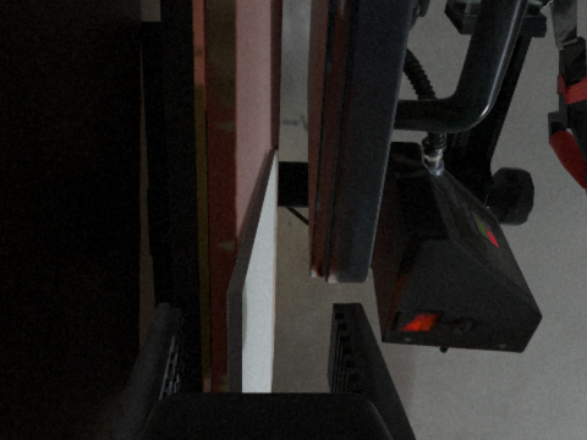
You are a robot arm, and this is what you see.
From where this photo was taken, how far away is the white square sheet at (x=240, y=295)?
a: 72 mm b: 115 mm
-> b
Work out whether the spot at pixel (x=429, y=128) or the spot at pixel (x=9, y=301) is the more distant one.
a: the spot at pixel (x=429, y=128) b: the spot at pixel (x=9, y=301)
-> a
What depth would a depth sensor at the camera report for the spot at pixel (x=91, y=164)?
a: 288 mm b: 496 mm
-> a
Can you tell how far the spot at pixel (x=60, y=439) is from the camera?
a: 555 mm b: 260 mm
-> b
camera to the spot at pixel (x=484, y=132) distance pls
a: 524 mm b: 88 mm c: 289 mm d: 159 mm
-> a
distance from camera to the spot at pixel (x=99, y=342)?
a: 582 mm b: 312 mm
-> b
